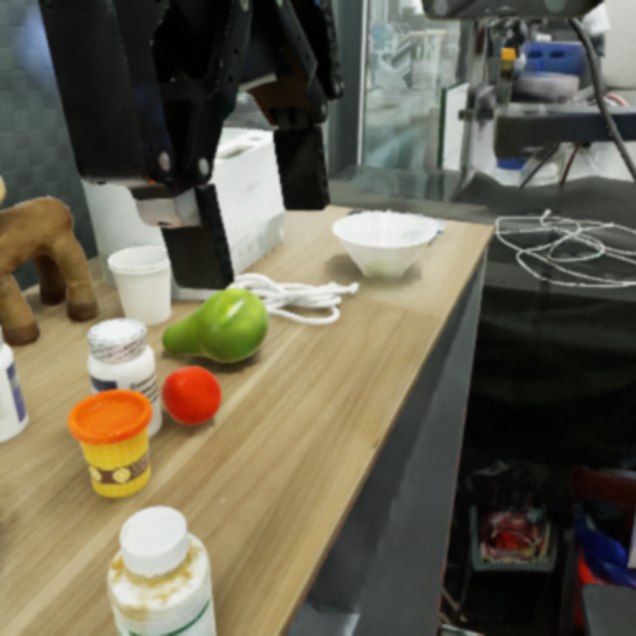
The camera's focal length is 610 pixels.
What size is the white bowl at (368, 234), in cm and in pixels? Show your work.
Actual size ≈ 9.2 cm
Edges: (343, 245), (425, 245)
Size in the image = 425 − 343 = 82 px
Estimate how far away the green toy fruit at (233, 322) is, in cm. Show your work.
Actual size ≈ 8.3 cm
Edges: (190, 356), (262, 301)
Size in the image = √((262 − 190)² + (356 − 301)²) = 91 px
Depth = focal length × actual size / size in the image = 610 × 8.3 / 91 = 55.6 cm
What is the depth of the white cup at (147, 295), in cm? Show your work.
Actual size ≈ 8.4 cm
Edges: (135, 247), (154, 324)
Size in the image = √((154 − 135)² + (324 − 247)²) = 79 px
Depth = focal length × actual size / size in the image = 610 × 8.4 / 79 = 64.9 cm
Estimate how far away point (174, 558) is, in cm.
24.2
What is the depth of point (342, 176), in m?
1.628
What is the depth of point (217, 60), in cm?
18.9
